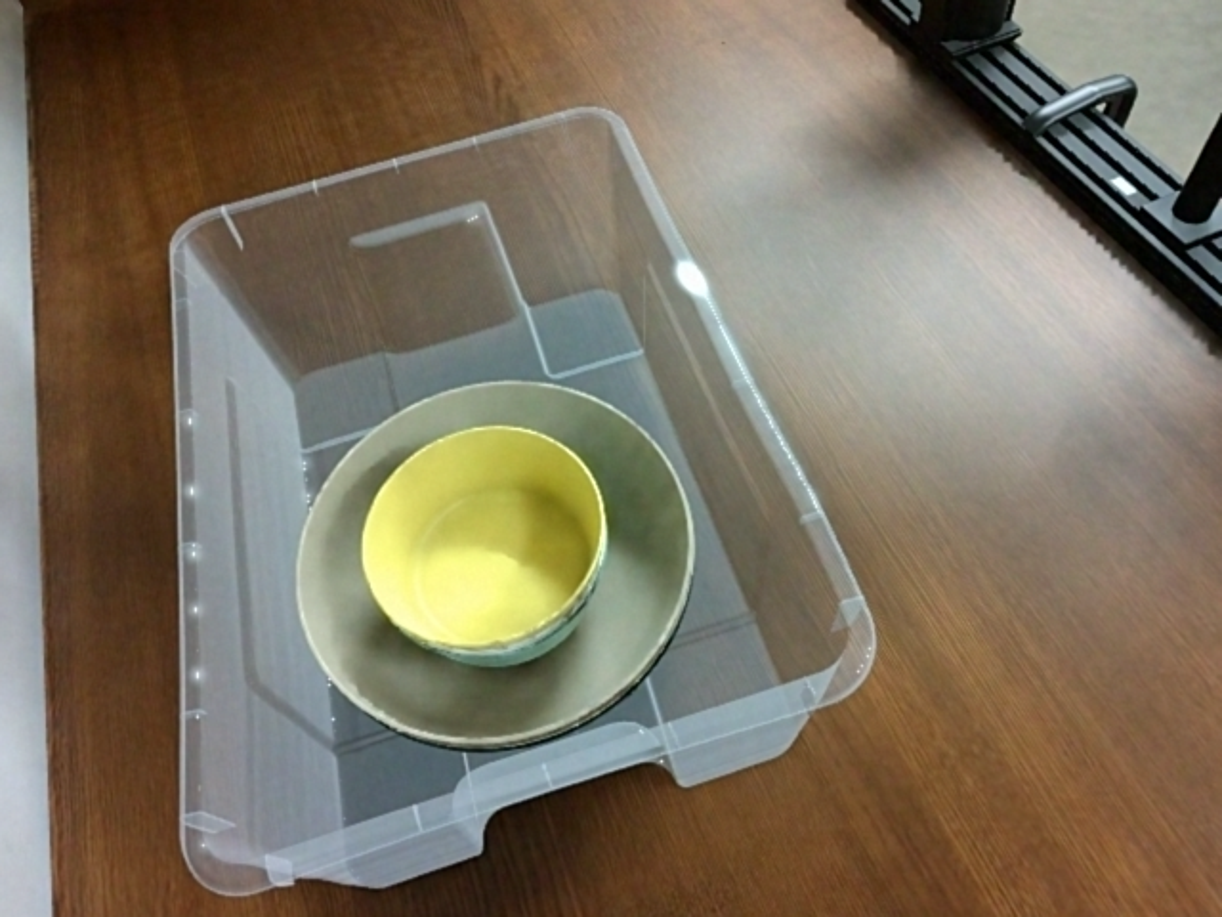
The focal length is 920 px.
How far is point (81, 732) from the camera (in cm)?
51.5
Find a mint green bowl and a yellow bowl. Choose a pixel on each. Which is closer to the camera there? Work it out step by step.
Mint green bowl: at (514, 654), depth ≈ 43.3 cm
Yellow bowl: at (434, 564), depth ≈ 48.8 cm
Comparison: 43.3 < 48.8
Closer: mint green bowl
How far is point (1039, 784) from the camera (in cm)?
44.6
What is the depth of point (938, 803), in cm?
44.6
